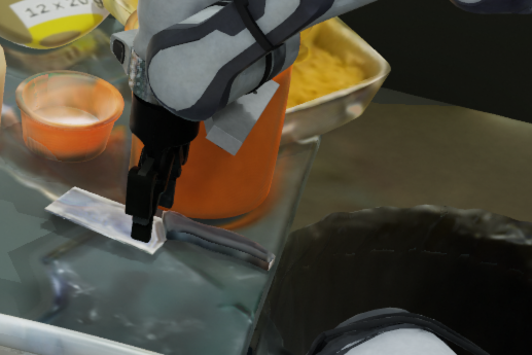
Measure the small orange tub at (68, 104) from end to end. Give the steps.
Physical span ~ 11.5 cm
Edges: (21, 116), (120, 116)
Span in pixels = 120 - 21 = 99 px
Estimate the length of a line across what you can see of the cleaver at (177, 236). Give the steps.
Physical span ~ 26.4 cm
Edges: (49, 205), (274, 260)
Span in pixels = sqrt((274 - 49)**2 + (260 - 205)**2) = 232 px
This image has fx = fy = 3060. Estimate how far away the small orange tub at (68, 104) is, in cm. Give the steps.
Depth = focal length * physical span / span in pixels = 3060 * 11.5 / 99 = 355.5 cm
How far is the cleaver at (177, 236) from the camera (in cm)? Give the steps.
Depth = focal length * physical span / span in pixels = 3060 * 26.4 / 232 = 348.2 cm
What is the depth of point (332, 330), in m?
2.082
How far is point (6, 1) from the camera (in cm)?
375.3
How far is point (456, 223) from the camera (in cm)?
380.7
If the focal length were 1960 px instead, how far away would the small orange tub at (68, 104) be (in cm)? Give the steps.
Depth = focal length * physical span / span in pixels = 1960 * 11.5 / 99 = 227.7 cm
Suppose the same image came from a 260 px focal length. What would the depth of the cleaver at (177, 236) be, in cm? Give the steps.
Depth = focal length * physical span / span in pixels = 260 * 26.4 / 232 = 29.6 cm
